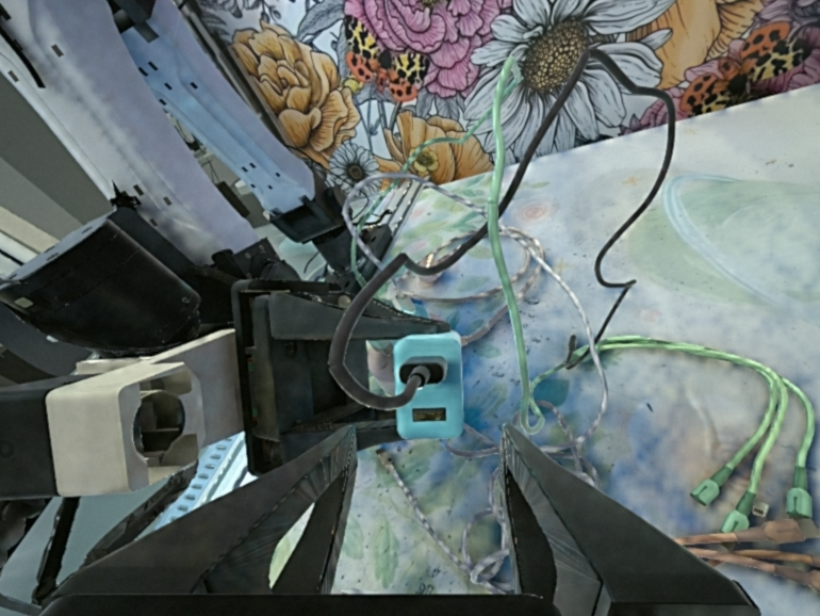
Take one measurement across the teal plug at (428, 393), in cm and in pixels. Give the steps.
Physical size ~ 4.1 cm
Edges: (426, 334), (431, 439)
Apparent size = sqrt((431 - 426)**2 + (439 - 334)**2) = 105 px
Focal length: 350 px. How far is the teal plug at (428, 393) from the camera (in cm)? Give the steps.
Depth = focal length * physical size / apparent size = 350 * 4.1 / 105 = 13.7 cm
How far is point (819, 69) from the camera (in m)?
0.501
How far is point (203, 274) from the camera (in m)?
0.227
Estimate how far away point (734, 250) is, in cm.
33.1
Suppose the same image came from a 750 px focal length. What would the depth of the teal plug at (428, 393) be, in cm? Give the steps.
Depth = focal length * physical size / apparent size = 750 * 4.1 / 105 = 29.3 cm
